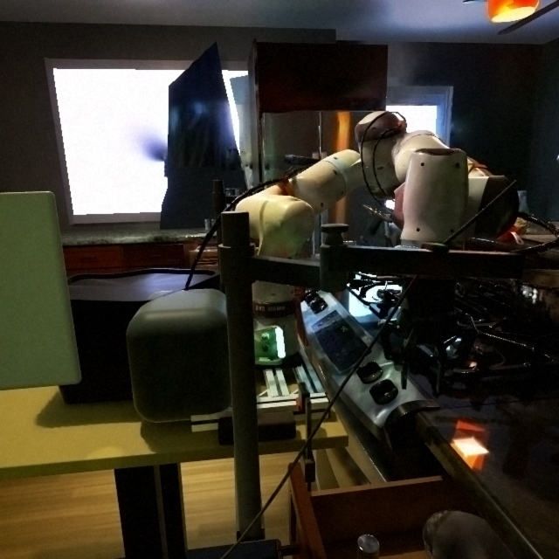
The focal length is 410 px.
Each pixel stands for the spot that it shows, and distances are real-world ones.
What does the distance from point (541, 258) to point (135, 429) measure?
3.688 feet

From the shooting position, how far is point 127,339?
74.6cm

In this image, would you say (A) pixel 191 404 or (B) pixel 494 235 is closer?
(B) pixel 494 235

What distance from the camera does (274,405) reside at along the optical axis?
2.633 ft

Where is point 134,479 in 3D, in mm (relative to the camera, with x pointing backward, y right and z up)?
(-854, -304, -420)

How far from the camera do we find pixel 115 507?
1.66m

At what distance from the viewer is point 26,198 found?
0.729 feet

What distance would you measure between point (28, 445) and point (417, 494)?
2.290ft

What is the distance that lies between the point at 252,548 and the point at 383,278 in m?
1.17

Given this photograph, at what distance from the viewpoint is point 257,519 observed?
0.49 meters

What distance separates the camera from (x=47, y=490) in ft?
5.79

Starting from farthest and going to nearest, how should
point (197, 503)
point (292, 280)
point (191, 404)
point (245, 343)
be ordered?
point (197, 503), point (191, 404), point (245, 343), point (292, 280)

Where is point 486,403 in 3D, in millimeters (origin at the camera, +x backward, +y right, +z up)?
(-680, 346, -207)

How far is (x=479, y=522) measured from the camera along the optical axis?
1.998 ft

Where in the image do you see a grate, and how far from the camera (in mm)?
[538, 343], 804 mm

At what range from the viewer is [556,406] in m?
0.67

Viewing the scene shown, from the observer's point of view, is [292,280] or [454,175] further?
[454,175]

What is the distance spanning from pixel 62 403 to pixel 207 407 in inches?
14.41
